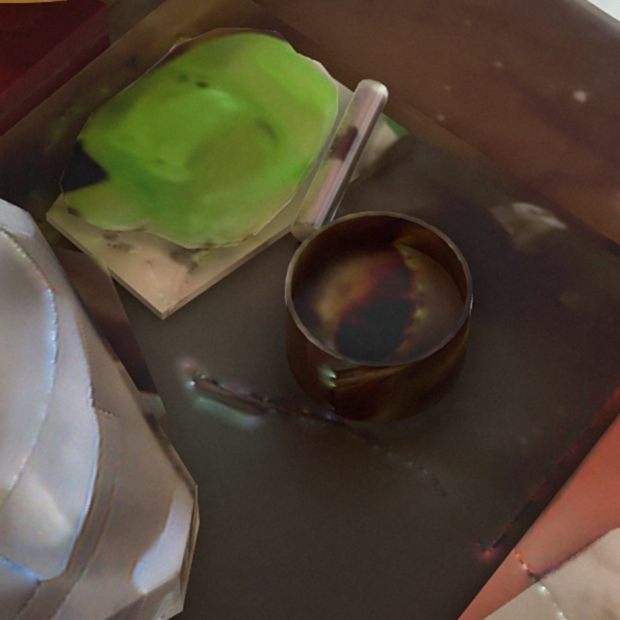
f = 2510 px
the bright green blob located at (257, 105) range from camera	60.8 centimeters.
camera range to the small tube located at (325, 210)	59.3 centimeters.
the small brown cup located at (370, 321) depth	56.9 centimeters.
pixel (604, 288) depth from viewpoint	59.4 centimeters.
